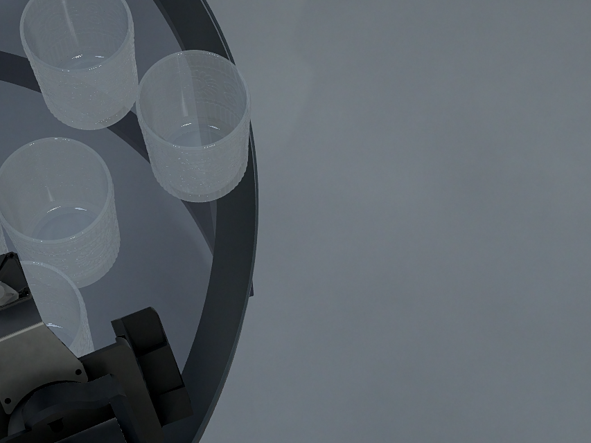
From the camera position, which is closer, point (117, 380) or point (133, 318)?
point (117, 380)

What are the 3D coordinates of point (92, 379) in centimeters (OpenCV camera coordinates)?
(-11.0, 8.6, 76.6)

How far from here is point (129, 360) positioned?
2.525ft

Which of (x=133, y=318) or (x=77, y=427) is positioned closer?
(x=77, y=427)

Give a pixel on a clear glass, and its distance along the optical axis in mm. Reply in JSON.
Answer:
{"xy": [194, 102], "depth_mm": 1034}

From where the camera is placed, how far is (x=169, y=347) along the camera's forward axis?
2.620 feet

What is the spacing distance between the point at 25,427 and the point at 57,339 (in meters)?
0.06

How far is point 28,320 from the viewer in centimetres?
74.5

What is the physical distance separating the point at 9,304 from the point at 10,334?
21mm

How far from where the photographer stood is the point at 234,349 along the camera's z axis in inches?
38.95

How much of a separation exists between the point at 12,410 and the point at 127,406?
0.258ft

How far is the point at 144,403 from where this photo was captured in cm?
77.9

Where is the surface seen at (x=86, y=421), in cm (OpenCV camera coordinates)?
(-10.6, 10.2, 71.8)

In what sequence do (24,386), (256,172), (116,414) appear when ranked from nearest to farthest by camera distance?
1. (116,414)
2. (24,386)
3. (256,172)

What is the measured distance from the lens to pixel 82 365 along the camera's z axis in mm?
759

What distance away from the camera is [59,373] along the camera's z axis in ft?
2.48

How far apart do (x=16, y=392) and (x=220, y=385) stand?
24.7 centimetres

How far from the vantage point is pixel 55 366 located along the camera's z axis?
0.76 m
